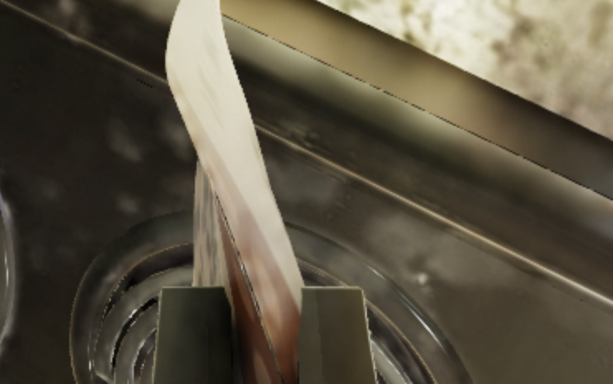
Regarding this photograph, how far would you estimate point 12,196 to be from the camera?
50.6 cm

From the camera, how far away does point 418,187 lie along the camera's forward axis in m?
0.417

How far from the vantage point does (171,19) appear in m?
0.439

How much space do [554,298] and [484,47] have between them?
0.315ft

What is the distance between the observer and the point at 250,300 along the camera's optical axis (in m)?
0.110

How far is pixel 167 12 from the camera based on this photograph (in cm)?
44.2

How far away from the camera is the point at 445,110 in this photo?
1.462 feet

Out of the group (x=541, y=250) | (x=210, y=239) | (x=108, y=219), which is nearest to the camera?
(x=210, y=239)

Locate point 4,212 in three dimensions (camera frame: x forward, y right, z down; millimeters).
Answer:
(512, -126, 9)

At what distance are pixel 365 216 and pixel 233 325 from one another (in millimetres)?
319

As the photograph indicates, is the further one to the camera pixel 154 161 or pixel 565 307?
pixel 154 161

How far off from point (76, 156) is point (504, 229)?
0.172 m

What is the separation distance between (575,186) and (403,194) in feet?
0.192

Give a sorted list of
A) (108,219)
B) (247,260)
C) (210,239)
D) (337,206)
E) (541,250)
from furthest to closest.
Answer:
1. (108,219)
2. (337,206)
3. (541,250)
4. (210,239)
5. (247,260)

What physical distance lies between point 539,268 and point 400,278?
5.2 centimetres

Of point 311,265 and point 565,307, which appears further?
point 311,265

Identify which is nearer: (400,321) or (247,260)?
(247,260)

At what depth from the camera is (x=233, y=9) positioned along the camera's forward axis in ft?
1.512

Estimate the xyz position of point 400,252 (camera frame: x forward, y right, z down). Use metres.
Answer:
(0.443, 0.033, 0.021)

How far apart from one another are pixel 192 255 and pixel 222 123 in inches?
14.49

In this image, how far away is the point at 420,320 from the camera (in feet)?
1.476

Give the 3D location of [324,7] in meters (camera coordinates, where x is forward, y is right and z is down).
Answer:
(0.482, 0.007, -0.072)

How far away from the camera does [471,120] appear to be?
0.445 metres
